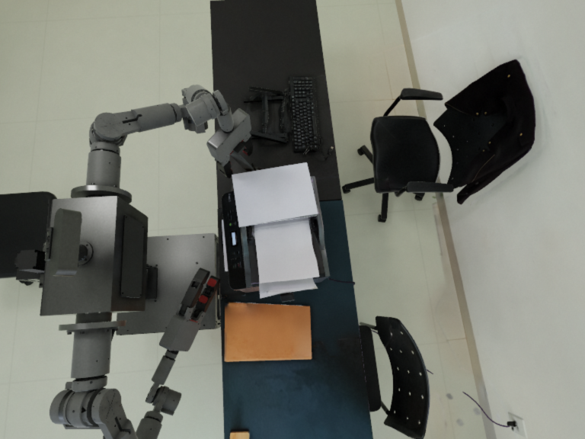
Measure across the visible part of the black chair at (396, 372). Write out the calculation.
True size ~ 48.4 cm
Endpoints: (389, 317), (404, 434)
Apparent size = sqrt((404 - 389)**2 + (434 - 317)**2) = 118 px
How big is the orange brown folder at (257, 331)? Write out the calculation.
True size ~ 36.7 cm
Endpoints: (224, 331), (310, 331)
Apparent size = 310 - 224 = 86 px
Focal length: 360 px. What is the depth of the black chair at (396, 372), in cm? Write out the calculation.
Distance from the camera = focal length * true size / apparent size = 360 * 48.4 / 118 = 147.7 cm
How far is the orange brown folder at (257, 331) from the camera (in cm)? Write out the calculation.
Distance from the camera = focal length * true size / apparent size = 360 * 36.7 / 86 = 153.6 cm
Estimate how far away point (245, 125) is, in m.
1.262
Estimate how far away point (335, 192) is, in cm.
170.7
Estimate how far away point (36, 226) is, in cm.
188.8
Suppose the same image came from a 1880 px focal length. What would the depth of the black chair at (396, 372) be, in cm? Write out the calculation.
Distance from the camera = focal length * true size / apparent size = 1880 * 48.4 / 118 = 771.1 cm
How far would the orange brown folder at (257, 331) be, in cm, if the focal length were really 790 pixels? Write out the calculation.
Distance from the camera = focal length * true size / apparent size = 790 * 36.7 / 86 = 337.1 cm
